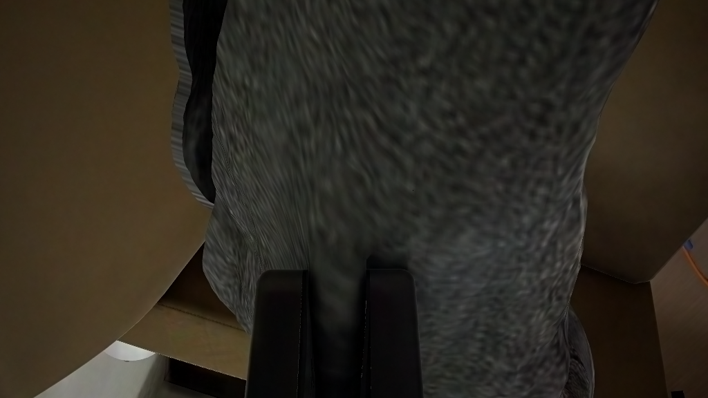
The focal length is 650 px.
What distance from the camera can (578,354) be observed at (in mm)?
187

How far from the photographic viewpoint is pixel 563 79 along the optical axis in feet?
0.267

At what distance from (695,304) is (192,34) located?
155.4 centimetres

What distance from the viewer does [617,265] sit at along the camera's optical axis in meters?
0.811

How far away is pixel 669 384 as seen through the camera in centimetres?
167.0

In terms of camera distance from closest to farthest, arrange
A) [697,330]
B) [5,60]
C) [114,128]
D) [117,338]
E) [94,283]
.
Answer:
[5,60] < [114,128] < [94,283] < [117,338] < [697,330]

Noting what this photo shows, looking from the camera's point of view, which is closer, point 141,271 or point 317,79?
point 317,79

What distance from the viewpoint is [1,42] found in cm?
32.6

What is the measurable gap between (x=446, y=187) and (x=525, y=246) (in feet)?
0.053

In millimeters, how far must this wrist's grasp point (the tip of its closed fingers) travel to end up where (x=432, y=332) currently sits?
16

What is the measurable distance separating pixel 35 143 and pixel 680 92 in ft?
1.828

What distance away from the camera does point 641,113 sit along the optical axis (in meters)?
0.640

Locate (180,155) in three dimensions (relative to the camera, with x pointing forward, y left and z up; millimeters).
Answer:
(199, 53, 14)

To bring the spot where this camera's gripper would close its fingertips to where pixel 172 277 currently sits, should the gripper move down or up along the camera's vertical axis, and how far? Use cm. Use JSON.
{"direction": "down", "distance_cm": 5.9}

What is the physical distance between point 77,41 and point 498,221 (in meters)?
0.333

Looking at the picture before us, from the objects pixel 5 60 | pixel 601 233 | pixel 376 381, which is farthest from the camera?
pixel 601 233

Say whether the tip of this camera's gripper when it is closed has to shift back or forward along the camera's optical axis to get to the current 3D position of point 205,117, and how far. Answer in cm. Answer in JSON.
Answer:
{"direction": "forward", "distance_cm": 11.6}

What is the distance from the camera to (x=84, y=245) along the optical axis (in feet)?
1.557

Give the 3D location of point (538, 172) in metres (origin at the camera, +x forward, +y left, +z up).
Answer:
(0.087, -0.025, 0.004)

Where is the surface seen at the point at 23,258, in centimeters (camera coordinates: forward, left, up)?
(43.6, 22.3, -4.0)

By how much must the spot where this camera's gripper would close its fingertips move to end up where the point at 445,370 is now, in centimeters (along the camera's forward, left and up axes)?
(1.2, -1.8, -1.2)

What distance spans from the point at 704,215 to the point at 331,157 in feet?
2.465

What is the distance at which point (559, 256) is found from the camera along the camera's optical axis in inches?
3.84

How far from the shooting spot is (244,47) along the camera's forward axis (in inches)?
4.17

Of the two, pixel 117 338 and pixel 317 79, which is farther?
pixel 117 338

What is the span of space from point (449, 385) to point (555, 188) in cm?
4.3

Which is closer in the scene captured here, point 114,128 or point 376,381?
point 376,381
